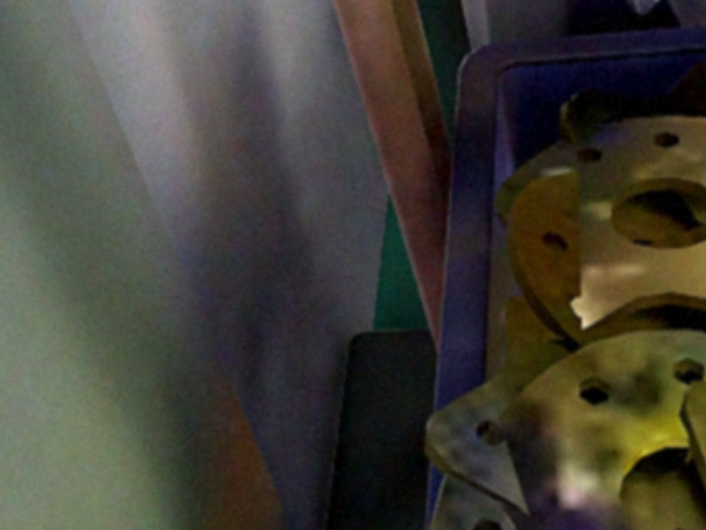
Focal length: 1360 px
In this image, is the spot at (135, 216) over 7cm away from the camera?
Yep.
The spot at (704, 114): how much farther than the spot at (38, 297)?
6.3cm.
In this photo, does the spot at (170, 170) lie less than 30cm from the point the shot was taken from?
Yep.
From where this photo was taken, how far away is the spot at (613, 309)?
16.3cm.
